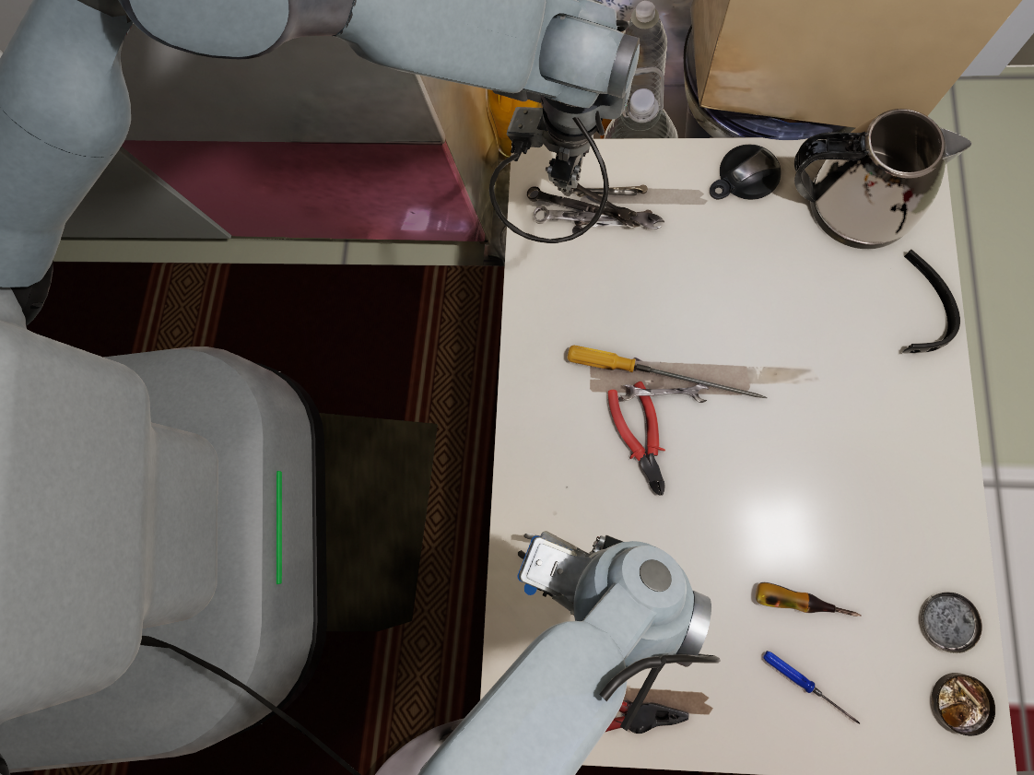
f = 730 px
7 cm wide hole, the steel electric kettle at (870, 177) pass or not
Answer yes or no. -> No
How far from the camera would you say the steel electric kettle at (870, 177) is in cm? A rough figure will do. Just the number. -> 90
